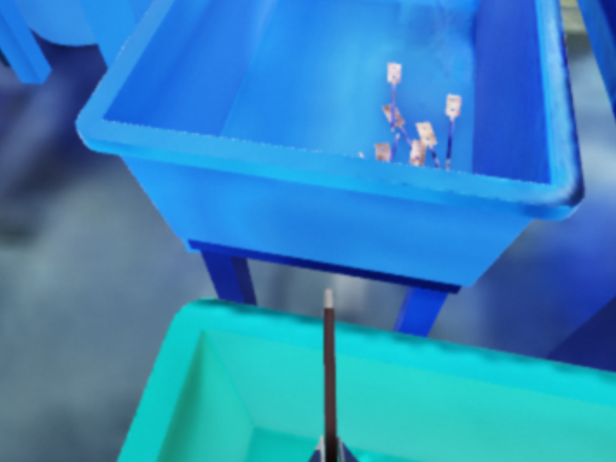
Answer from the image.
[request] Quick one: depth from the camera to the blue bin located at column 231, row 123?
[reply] about 501 millimeters
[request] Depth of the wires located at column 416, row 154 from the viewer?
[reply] about 466 millimeters
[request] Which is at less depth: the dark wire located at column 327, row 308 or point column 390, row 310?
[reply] the dark wire located at column 327, row 308
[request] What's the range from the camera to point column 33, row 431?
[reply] about 710 millimeters
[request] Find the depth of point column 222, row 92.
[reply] about 483 millimeters
